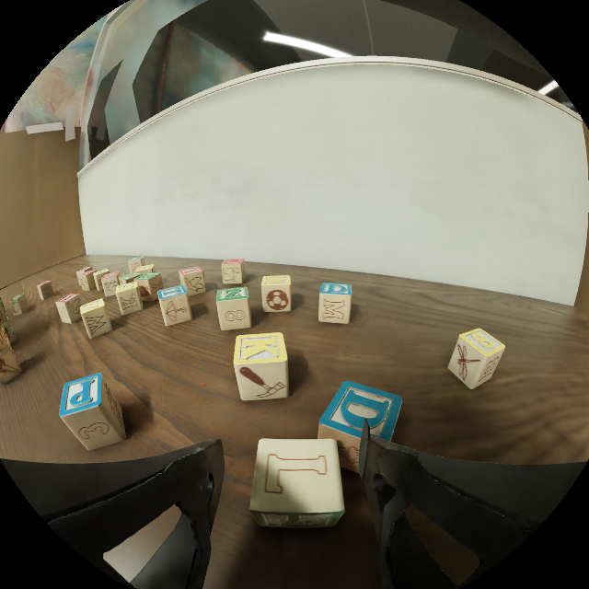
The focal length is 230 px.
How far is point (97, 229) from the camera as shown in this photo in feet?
2.085

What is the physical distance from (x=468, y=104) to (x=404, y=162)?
0.168 metres

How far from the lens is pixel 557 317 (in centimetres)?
19.2

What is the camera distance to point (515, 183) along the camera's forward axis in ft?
0.721

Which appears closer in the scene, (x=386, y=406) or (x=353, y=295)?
(x=386, y=406)

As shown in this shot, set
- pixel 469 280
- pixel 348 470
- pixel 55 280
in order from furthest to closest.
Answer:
pixel 55 280 → pixel 469 280 → pixel 348 470

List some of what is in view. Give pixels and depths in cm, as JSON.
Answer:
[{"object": "letter block", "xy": [99, 408], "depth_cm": 7.7}, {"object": "cream block", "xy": [306, 474], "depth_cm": 6.2}]

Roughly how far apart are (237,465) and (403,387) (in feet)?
0.369

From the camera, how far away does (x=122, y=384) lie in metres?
0.130

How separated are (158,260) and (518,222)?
2.412 ft

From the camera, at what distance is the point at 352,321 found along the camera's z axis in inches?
8.75

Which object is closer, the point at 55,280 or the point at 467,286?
the point at 467,286

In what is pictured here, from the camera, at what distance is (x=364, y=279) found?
0.341 metres

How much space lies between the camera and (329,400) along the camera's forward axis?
13.1cm

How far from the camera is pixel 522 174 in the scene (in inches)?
8.18

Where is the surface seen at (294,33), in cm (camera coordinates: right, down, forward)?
(-0.1, -53.0, 25.5)

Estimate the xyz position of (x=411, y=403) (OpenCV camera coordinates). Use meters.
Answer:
(0.073, 0.068, 0.122)

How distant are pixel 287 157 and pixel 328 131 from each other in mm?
82
